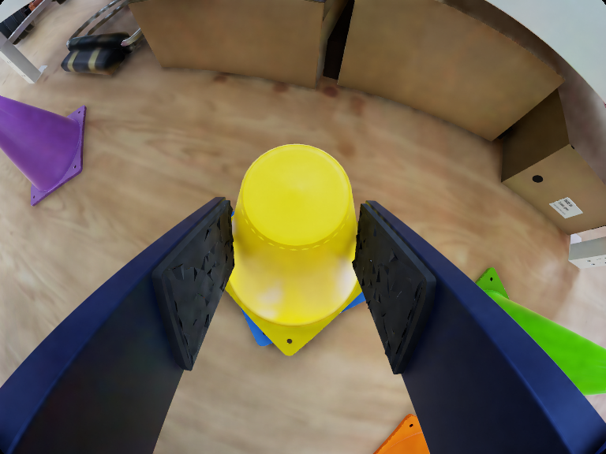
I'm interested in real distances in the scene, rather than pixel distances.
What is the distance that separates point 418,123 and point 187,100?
0.29m

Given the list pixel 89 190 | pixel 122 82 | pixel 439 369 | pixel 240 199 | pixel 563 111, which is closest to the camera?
pixel 439 369

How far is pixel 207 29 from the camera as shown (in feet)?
0.69

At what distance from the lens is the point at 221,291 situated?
0.242 feet

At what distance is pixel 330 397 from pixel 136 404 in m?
0.24

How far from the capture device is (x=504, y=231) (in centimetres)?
25.3

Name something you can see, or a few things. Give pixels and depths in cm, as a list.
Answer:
- purple cone (57, 154): 22.5 cm
- striped padded cylinder (95, 60): 26.1 cm

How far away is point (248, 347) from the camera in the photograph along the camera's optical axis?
22.2 centimetres

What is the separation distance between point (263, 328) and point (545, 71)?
36.9 cm

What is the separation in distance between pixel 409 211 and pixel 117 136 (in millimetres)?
368

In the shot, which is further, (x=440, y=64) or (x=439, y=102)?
(x=439, y=102)

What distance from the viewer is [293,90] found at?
27.9cm

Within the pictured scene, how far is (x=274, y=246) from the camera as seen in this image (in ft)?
0.19

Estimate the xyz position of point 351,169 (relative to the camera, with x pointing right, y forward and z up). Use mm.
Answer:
(50, 260, 59)

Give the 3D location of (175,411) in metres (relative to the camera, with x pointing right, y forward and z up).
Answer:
(-0.136, 0.203, -0.197)

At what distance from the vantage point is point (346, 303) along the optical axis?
0.22m

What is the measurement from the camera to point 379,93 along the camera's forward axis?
275 mm

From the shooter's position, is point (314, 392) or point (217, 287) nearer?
point (217, 287)
